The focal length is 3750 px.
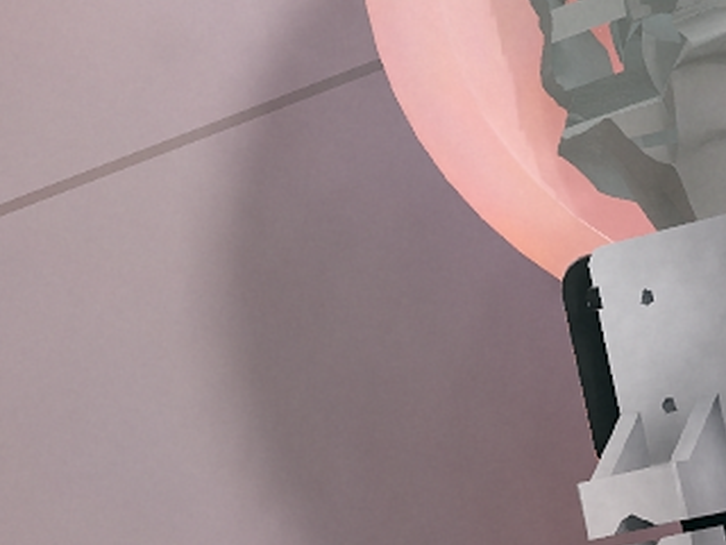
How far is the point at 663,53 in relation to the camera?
0.820 metres

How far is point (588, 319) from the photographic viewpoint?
2.253ft

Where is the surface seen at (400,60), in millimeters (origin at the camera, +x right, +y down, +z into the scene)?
(8, -46, 815)

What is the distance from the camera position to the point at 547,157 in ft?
2.831

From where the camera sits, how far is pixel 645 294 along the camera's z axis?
0.675 m

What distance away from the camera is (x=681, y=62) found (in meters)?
0.802

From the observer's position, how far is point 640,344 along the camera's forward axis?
673 millimetres

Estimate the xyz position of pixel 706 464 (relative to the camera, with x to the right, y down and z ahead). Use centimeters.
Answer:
(6.0, 3.4, 65.5)

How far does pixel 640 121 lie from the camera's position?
0.814m

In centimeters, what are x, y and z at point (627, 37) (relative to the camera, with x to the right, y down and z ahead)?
(5.8, -5.2, 82.5)

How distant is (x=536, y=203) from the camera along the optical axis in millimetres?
785

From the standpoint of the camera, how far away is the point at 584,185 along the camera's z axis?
2.853 ft
